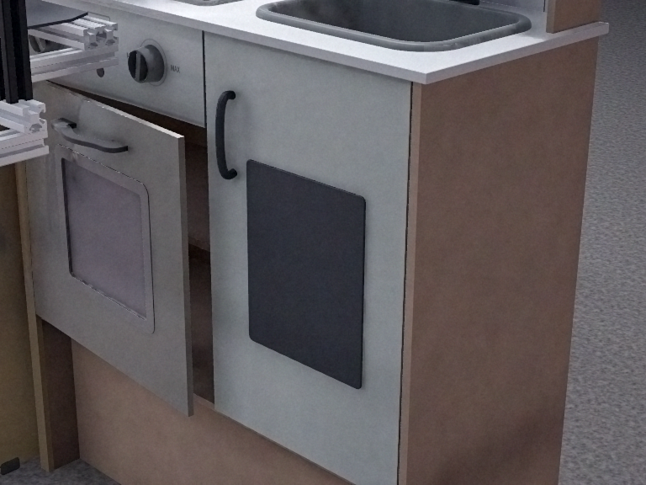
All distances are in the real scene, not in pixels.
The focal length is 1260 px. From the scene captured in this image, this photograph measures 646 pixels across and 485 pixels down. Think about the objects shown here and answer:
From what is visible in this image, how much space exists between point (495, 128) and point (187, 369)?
443 mm

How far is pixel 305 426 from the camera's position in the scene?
51.26 inches

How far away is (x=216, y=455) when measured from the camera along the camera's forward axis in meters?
1.522

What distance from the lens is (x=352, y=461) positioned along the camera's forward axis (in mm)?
1264

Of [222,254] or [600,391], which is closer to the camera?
[222,254]

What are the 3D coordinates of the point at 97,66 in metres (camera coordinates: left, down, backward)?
(0.214, -0.167, -1.195)

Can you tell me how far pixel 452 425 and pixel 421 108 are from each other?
0.346m

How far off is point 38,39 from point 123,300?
31.0 cm

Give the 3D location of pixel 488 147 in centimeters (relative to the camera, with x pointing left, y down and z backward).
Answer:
(-15.3, -8.7, -116.4)

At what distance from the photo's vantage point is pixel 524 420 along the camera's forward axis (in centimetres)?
135.0

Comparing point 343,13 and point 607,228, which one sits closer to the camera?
point 343,13

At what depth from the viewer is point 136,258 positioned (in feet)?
4.602

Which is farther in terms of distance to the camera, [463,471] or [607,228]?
[607,228]

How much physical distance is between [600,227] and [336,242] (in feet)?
4.965

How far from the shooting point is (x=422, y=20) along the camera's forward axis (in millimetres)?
1319

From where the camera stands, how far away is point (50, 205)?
1529 millimetres

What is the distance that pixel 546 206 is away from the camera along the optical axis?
4.151 feet

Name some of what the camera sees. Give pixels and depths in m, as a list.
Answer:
- stove knob [148,71]: 1.297 m
- oven door [121,178]: 1.376 m
